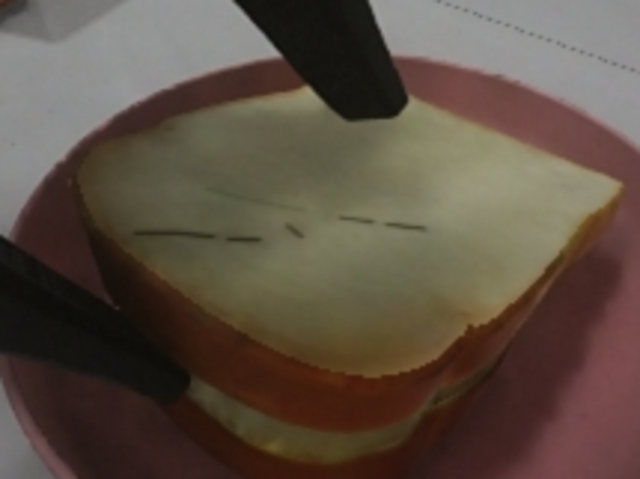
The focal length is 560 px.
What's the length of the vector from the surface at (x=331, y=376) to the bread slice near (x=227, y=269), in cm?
3.0
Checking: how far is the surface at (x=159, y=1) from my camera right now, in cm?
36.6
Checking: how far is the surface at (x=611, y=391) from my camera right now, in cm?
15.5
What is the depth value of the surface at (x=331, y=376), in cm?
8.7
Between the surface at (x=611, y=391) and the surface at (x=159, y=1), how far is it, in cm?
33.8
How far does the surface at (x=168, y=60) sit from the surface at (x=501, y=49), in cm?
18.7
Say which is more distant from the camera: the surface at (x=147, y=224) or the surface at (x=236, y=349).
surface at (x=147, y=224)
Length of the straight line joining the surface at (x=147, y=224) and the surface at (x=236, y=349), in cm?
3.5
